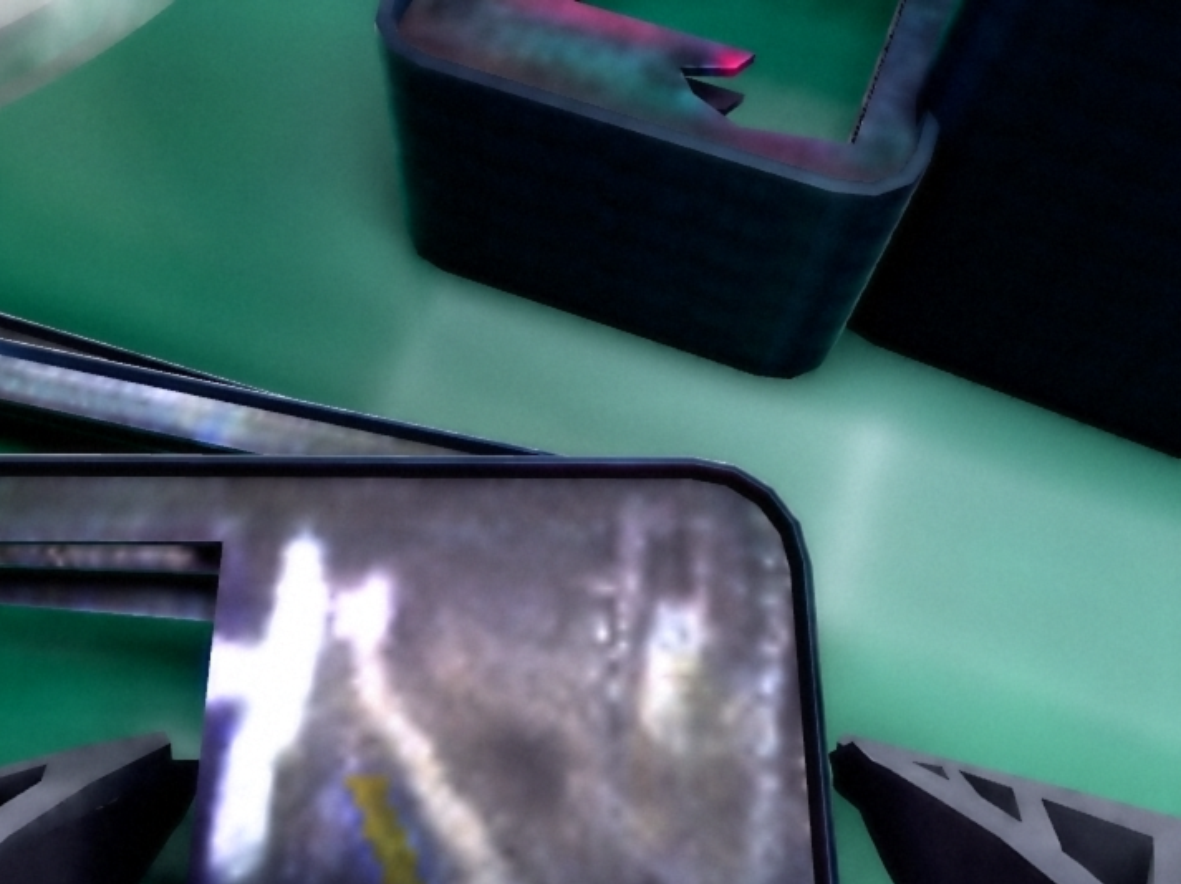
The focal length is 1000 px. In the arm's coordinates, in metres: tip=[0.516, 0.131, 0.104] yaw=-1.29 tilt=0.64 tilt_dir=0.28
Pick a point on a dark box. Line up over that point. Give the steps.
Dark box: at (641, 201)
Going straight down, the gripper lands at: (511, 776)
Gap right in the picture ≈ 0.017 m
Gap up in the picture ≈ 0.078 m
Picture right, in the arm's axes = (cos(yaw), sin(yaw)) = (cos(-1.29), sin(-1.29)) = (0.277, -0.961)
Picture up, in the arm's axes = (-sin(yaw), cos(yaw)) = (0.961, 0.277)
Move = gap right * picture right + gap up * picture up = 0.017 * (0.277, -0.961) + 0.078 * (0.961, 0.277) = (0.080, 0.005) m
New position = tip + move = (0.516, 0.131) + (0.080, 0.005) = (0.596, 0.136) m
Distance to move = sqrt(0.080^2 + 0.005^2) = 0.080 m
Lined up to begin with (within 0.02 m)? 0.080 >= 0.02, so no
